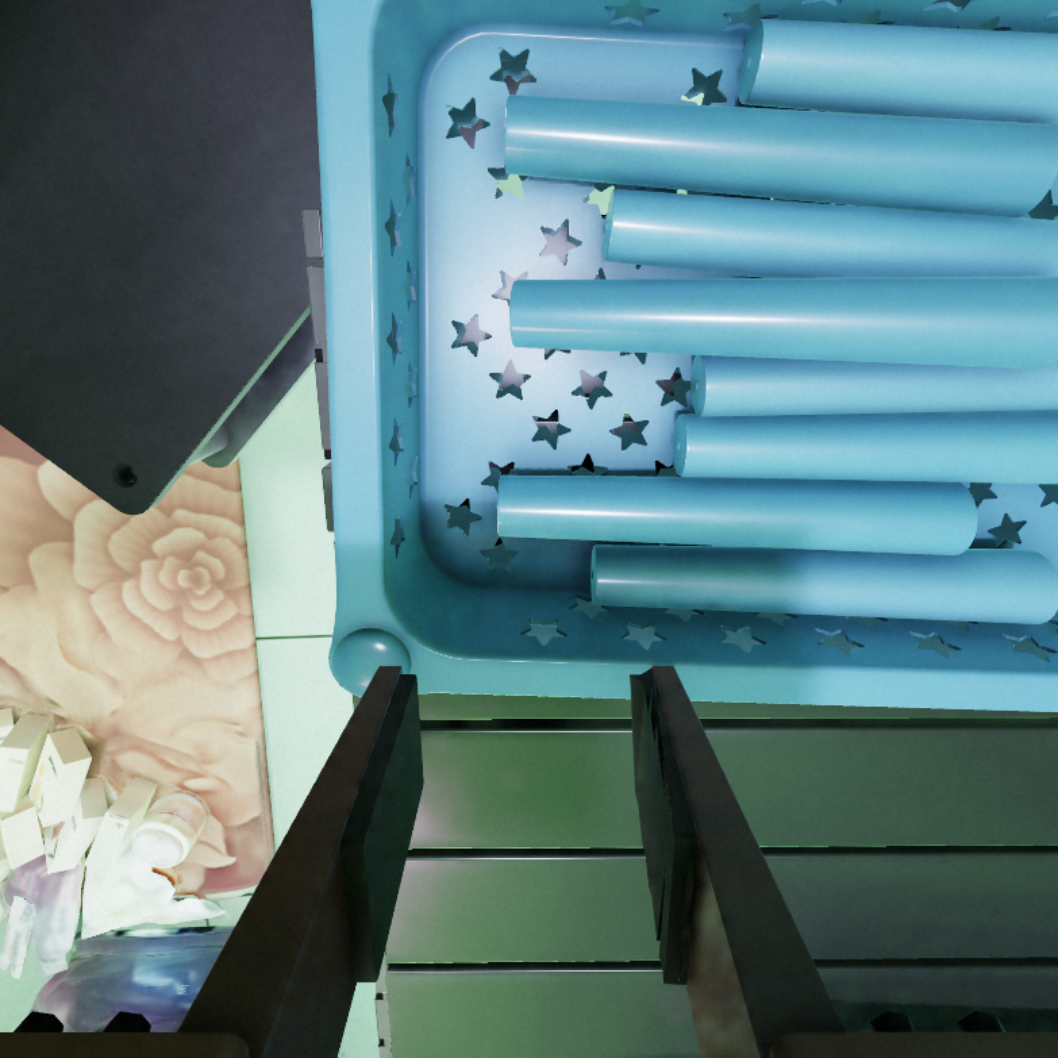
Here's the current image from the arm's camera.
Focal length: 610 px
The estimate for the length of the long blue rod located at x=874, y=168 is 13.0 centimetres.
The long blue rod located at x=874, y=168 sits 14.5 centimetres from the camera.
